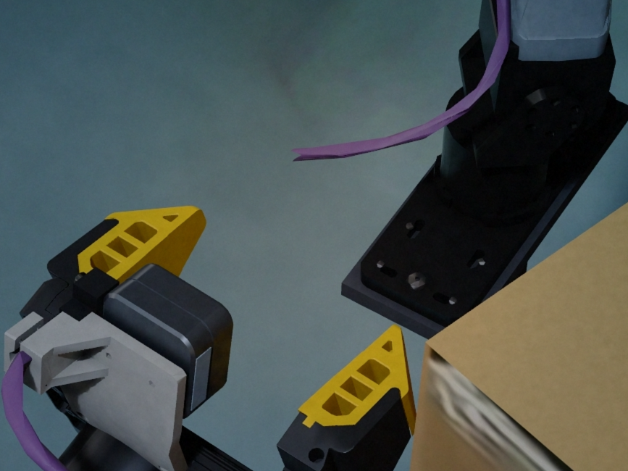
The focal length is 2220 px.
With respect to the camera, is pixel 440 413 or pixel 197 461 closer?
pixel 440 413

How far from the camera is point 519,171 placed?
126.2cm

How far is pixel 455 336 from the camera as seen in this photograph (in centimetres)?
66.5

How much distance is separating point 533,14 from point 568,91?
0.058 metres

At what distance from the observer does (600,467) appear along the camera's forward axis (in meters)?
0.637

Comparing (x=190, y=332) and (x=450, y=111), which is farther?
(x=450, y=111)

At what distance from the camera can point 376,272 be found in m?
1.274

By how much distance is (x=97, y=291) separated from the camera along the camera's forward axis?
0.783m

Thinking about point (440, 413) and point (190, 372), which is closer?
point (440, 413)

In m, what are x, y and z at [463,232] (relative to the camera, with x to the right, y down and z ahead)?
(0.087, -0.001, 1.292)

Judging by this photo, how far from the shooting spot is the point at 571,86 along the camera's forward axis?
3.945ft

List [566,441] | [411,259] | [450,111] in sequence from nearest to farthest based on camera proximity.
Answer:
[566,441] < [450,111] < [411,259]

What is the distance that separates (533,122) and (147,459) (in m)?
0.453

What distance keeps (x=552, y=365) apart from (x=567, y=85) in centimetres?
56.0

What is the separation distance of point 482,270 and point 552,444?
25.01 inches

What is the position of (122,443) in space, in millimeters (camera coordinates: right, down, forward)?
(-72, 78, 828)

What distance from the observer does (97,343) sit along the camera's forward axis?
30.59 inches

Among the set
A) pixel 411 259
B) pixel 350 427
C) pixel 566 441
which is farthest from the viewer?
pixel 411 259

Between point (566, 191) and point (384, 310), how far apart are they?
0.138 meters

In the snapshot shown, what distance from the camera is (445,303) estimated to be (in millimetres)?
1270

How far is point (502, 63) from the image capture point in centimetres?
117.9

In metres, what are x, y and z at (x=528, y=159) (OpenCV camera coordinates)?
(0.119, -0.043, 1.236)

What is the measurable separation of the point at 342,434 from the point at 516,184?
47.8 cm
